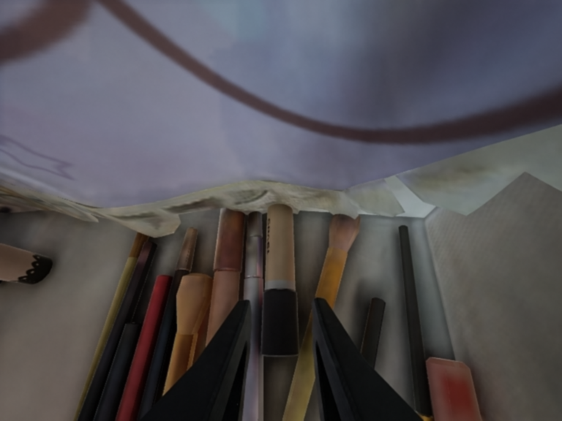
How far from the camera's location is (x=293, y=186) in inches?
4.73

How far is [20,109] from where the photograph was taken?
2.52 inches

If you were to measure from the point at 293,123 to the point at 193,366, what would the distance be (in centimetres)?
7.8

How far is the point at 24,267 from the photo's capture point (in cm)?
13.5

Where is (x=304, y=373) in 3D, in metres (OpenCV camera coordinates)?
(0.011, 0.075, 0.102)

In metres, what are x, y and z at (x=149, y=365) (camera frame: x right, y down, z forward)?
(-0.067, 0.079, 0.112)

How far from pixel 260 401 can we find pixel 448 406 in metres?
0.08

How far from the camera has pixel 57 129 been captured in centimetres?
7.2

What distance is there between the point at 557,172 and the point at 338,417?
83mm

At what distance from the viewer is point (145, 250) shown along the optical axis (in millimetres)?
141

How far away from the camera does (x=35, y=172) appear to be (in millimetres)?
89

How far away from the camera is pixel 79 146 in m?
0.08

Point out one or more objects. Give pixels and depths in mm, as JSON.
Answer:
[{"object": "pink beige cosmetic container", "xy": [30, 265], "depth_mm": 138}, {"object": "black eyeliner pencil", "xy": [373, 336], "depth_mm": 109}, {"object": "pink tube", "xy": [446, 373], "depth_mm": 94}, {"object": "large yellow handled brush", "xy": [192, 316], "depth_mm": 114}, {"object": "red pencil", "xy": [133, 383], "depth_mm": 106}]

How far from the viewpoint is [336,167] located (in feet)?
0.31

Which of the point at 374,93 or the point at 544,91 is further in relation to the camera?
the point at 374,93

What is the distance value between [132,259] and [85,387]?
2.58 inches

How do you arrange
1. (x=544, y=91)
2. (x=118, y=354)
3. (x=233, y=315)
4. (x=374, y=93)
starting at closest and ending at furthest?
(x=544, y=91)
(x=374, y=93)
(x=233, y=315)
(x=118, y=354)

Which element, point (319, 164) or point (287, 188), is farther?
point (287, 188)
